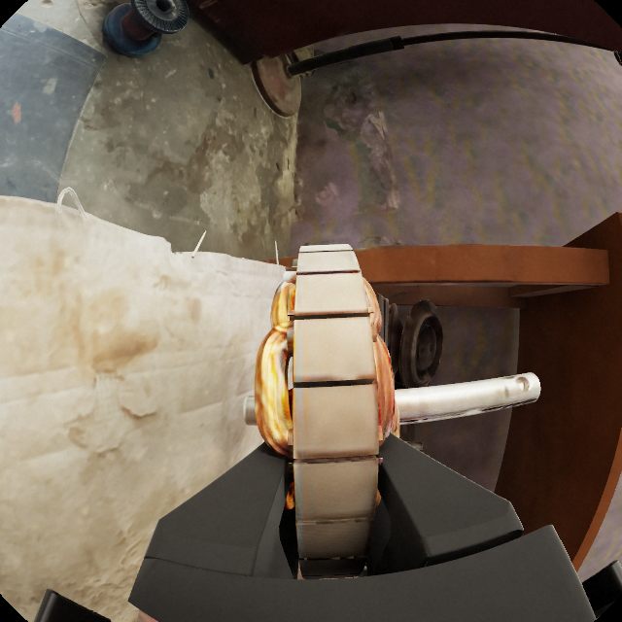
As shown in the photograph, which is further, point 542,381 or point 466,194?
point 466,194

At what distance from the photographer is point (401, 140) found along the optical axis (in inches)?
34.81

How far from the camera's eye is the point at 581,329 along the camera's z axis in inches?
13.75

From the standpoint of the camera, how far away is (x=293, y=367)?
0.063 metres

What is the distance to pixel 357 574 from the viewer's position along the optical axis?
0.063 m

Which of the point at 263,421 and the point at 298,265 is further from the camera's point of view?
the point at 298,265

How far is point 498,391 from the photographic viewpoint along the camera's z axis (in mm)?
119

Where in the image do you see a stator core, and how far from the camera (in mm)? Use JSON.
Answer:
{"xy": [305, 419], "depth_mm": 58}

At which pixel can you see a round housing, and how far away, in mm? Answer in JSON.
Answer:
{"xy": [418, 354], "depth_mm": 639}

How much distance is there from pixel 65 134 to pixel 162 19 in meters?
0.282

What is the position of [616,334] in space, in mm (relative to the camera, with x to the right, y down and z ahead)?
(429, 33, 242)

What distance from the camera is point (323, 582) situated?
2.7 centimetres

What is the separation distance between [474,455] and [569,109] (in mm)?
1358

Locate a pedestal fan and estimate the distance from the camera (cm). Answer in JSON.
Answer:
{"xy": [277, 88], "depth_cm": 79.8}

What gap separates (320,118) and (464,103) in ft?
1.921

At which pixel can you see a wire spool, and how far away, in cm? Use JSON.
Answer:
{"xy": [158, 19], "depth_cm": 27.9}

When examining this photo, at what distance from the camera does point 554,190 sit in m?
0.670

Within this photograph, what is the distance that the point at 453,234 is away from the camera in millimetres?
813

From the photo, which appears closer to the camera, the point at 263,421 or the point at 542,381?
the point at 263,421

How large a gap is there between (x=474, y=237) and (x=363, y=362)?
911mm

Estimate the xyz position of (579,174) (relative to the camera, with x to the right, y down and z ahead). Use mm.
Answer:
(945, -480, 622)
